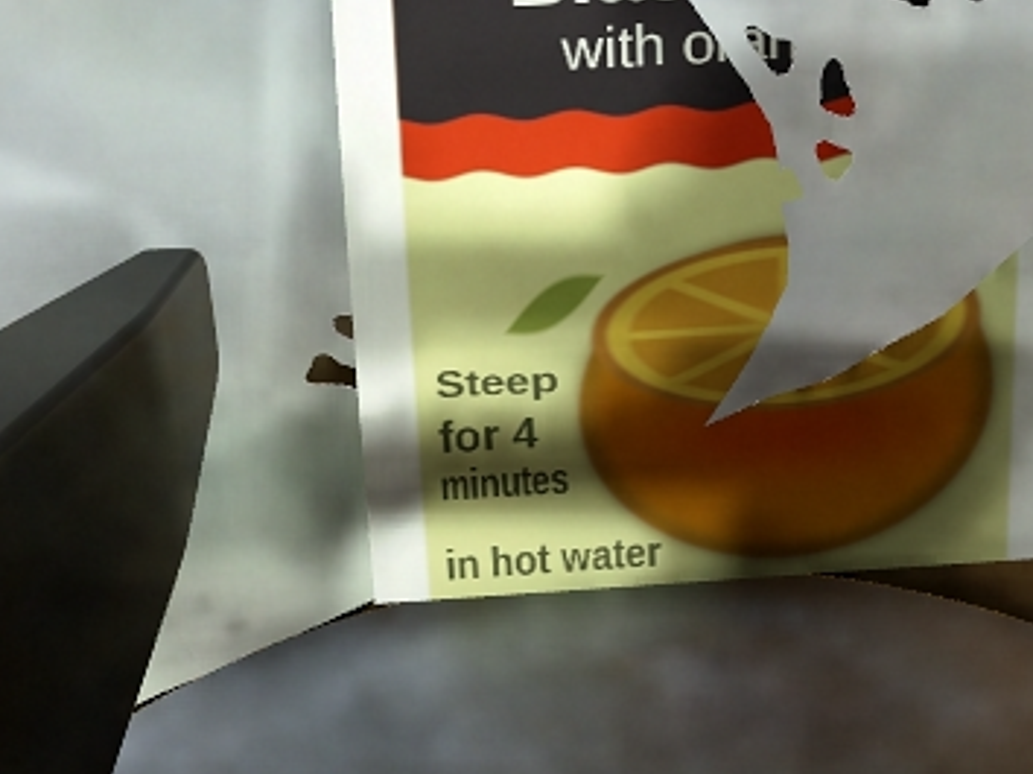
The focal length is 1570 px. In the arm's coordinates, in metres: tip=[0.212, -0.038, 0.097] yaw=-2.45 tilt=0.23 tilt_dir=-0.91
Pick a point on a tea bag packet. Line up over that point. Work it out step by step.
Tea bag packet: pixel (477, 89)
Where the gripper would land: (700, 288)
Offset right in the image ≈ -0.017 m
Offset up in the image ≈ 0.015 m
Image right, in the arm's axes = (cos(yaw), sin(yaw)) = (cos(-2.45), sin(-2.45)) = (-0.770, -0.638)
Image up, in the arm's axes = (-sin(yaw), cos(yaw)) = (0.638, -0.770)
Move = offset right * image right + offset up * image up = -0.017 * (-0.770, -0.638) + 0.015 * (0.638, -0.770) = (0.023, -0.001) m
Goal = tip + move = (0.212, -0.038) + (0.023, -0.001) = (0.235, -0.039) m
Distance to move = sqrt(0.023^2 + (-0.001)^2) = 0.023 m
Lined up to begin with (within 0.02 m)? 0.023 >= 0.02, so no
